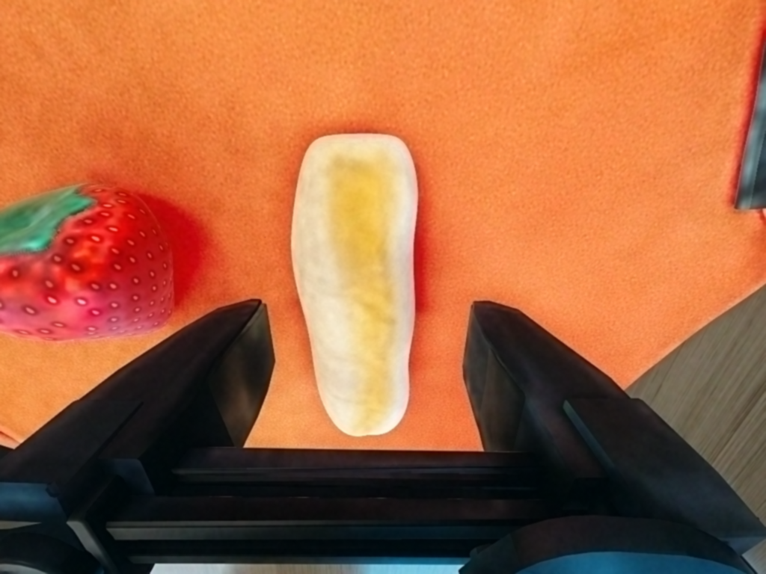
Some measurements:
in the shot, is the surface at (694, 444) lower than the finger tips yes
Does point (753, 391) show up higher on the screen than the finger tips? no
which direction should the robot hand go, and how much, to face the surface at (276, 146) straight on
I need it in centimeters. left by 2.5 and up by 4.6
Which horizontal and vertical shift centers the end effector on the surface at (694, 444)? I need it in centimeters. right by 14.4 and down by 7.5
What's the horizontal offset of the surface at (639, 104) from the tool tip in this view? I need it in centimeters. right by 7.1
